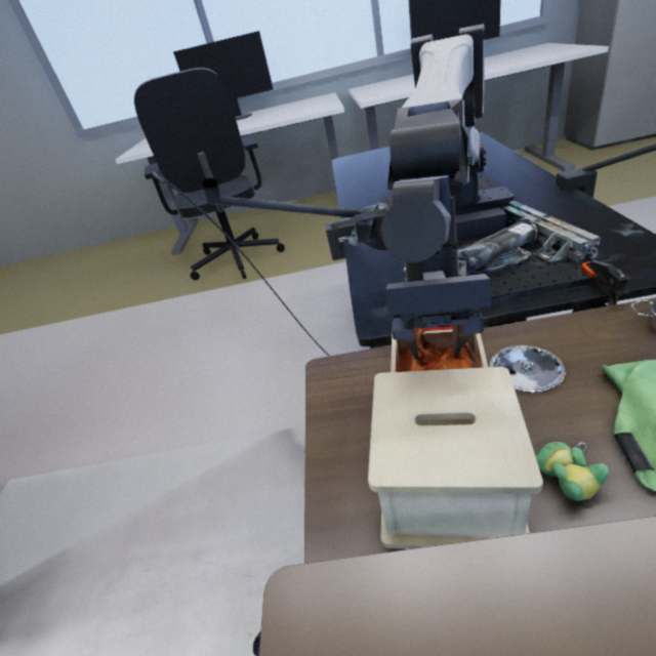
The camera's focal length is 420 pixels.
The estimated distance from the green doll at column 547, row 460 to the metallic grey cylinder at column 491, row 247 is 446 mm.
Looking through the camera, the silver pot lid at column 527, row 369 is about 596 mm away.
In this image, the depth of the metallic grey cylinder at column 491, row 247 is roughly 783 mm.
